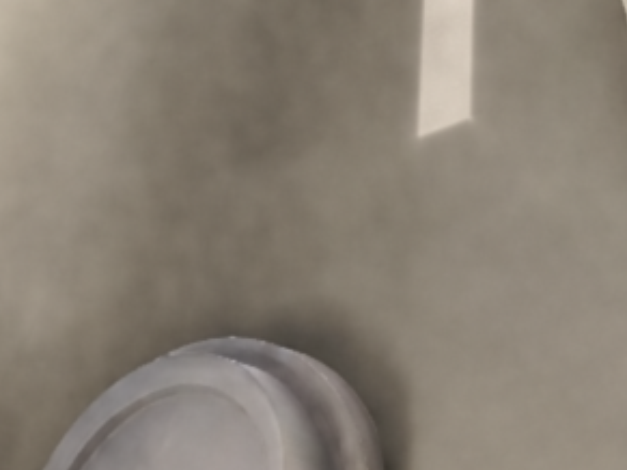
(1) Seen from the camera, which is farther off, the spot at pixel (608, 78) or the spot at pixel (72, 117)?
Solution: spot at pixel (72, 117)
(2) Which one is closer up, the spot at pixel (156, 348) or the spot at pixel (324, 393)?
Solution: spot at pixel (324, 393)
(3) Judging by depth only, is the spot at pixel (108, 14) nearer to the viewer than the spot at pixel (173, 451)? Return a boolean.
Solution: false
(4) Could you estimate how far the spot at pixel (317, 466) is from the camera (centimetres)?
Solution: 25.3
